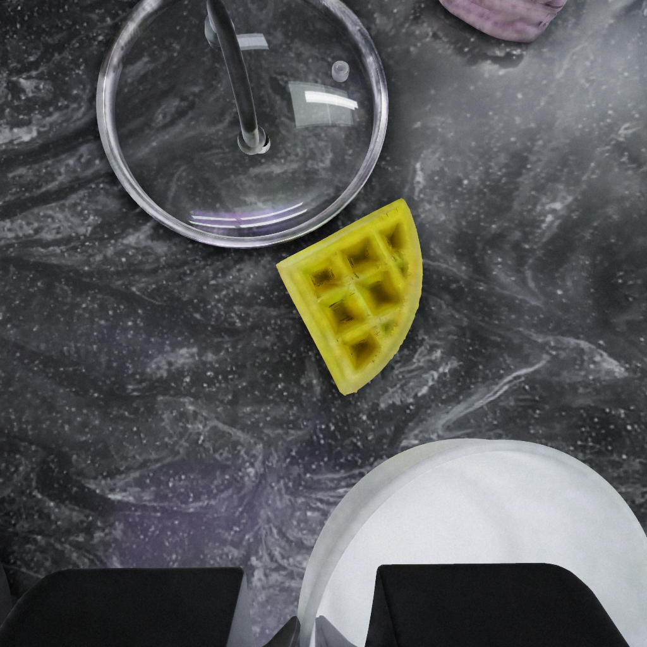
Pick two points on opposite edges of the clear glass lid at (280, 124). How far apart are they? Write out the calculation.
Physical span ≈ 16.7 cm
Edge pixels: (98, 124), (387, 124)
Span in the image = 387 - 98 = 289 px
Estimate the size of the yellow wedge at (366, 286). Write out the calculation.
Physical span ≈ 7.2 cm
Edge pixels: (338, 230), (399, 348)
Span in the image = √((399 - 338)² + (348 - 230)²) = 133 px
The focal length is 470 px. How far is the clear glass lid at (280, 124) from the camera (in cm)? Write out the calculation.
Depth = focal length × physical span / span in the image = 470 × 16.7 / 289 = 27.2 cm
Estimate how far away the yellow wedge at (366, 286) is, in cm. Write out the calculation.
Depth = focal length × physical span / span in the image = 470 × 7.2 / 133 = 25.4 cm
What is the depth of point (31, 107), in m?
0.280
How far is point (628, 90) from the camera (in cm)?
29.0
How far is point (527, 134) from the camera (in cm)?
28.8
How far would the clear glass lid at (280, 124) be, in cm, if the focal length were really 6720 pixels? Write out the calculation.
Depth = focal length × physical span / span in the image = 6720 × 16.7 / 289 = 388.3 cm
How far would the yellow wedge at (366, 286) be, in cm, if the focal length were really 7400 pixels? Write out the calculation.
Depth = focal length × physical span / span in the image = 7400 × 7.2 / 133 = 400.6 cm
